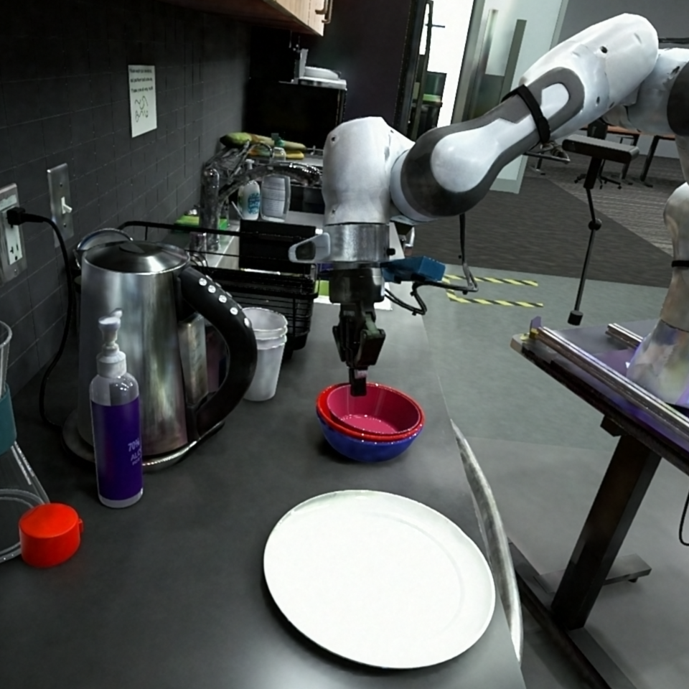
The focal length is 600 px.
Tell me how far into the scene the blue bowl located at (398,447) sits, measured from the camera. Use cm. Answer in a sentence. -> The depth of the blue bowl located at (398,447) is 74.0 centimeters.
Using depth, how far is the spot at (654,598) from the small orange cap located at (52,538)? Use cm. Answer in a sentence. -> Taking depth into account, the spot at (654,598) and the small orange cap located at (52,538) are 178.8 centimeters apart.
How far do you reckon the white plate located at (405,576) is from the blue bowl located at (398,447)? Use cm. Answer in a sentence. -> A straight line from the white plate located at (405,576) to the blue bowl located at (398,447) would be 18.4 centimeters long.
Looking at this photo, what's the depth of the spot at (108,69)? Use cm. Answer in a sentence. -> The depth of the spot at (108,69) is 102.8 centimeters.
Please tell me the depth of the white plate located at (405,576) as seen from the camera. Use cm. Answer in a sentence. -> The distance between the lens and the white plate located at (405,576) is 58.7 centimeters.
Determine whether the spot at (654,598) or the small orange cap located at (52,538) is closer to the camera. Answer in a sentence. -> When the spot at (654,598) and the small orange cap located at (52,538) are compared by distance to the camera, the closer is the small orange cap located at (52,538).
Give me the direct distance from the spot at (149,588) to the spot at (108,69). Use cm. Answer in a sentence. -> The 3D distance between the spot at (149,588) and the spot at (108,69) comes to 87.9 centimeters.
